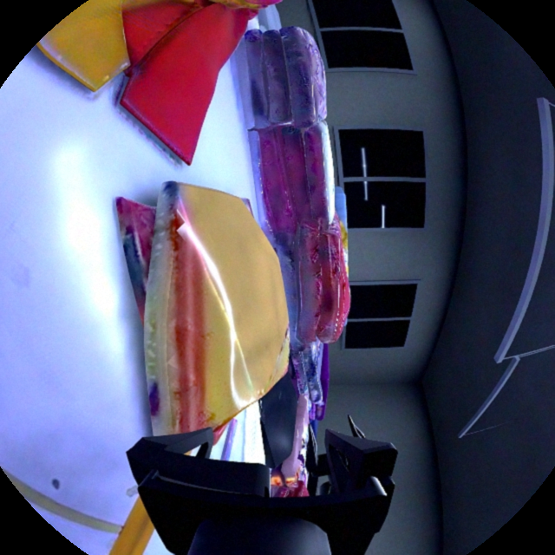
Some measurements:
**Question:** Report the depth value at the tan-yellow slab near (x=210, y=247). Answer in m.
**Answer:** 0.210 m.

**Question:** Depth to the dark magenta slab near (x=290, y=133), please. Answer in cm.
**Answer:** 45.9 cm.

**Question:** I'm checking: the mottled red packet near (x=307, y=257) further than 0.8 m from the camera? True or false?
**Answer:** False.

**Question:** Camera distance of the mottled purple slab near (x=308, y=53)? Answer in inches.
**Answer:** 12.7 in.

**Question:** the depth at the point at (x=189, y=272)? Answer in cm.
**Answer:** 18.7 cm.

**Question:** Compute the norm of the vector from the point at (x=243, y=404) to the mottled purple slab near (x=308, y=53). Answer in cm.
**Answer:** 64.2 cm.

